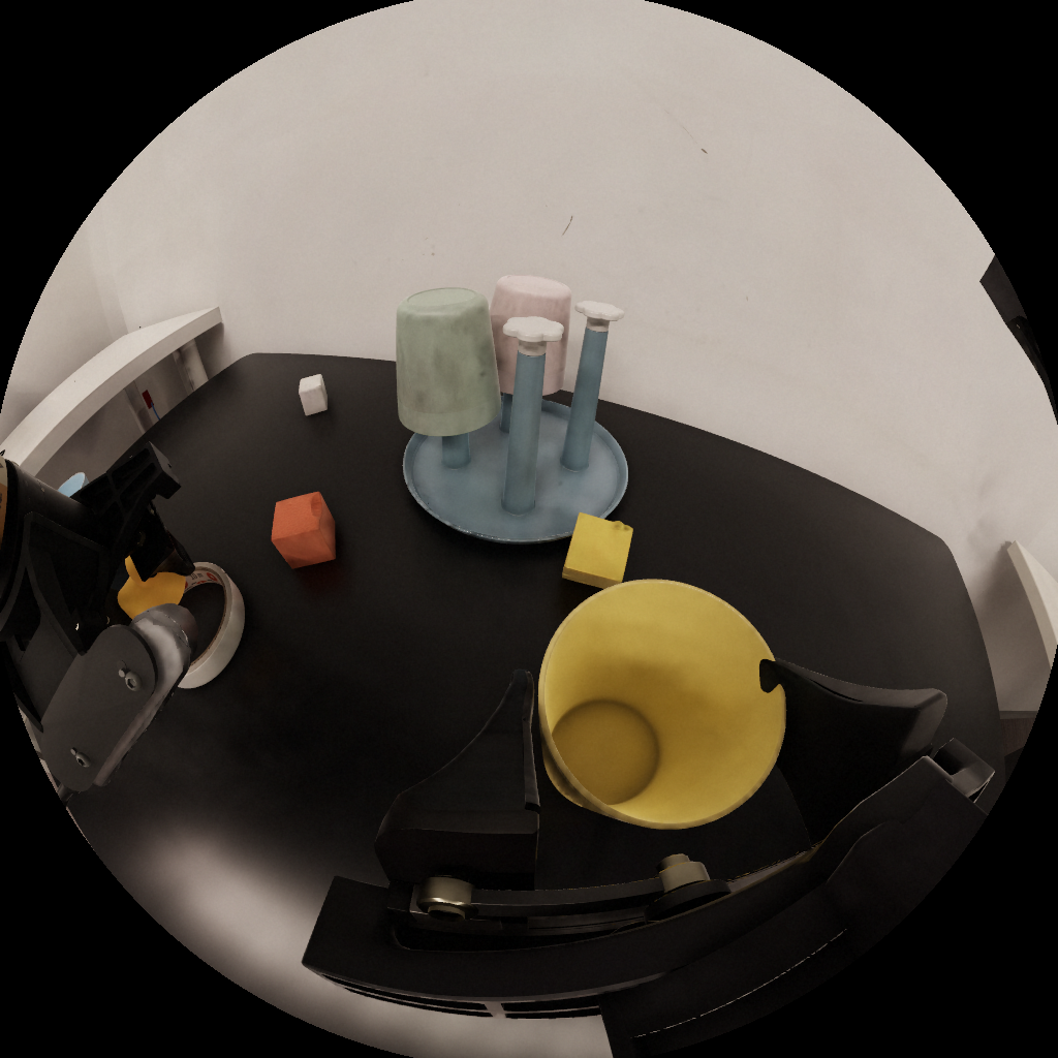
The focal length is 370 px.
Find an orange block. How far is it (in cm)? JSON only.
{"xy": [298, 529], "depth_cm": 20.2}
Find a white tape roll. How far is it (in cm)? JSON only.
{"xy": [218, 659], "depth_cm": 16.0}
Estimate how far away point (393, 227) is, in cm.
29.6
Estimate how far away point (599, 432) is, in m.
0.333
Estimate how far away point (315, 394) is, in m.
0.325
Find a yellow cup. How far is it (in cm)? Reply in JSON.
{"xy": [677, 711], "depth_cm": 13.7}
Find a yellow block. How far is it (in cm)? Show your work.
Position in the image: (596, 552)
Edges: (570, 544), (627, 558)
Apparent span = √((627 - 570)² + (558 - 544)²) = 59 px
Actual span ≈ 3.3 cm
Depth = focal length · actual span / apparent span = 370 · 3.3 / 59 = 20.7 cm
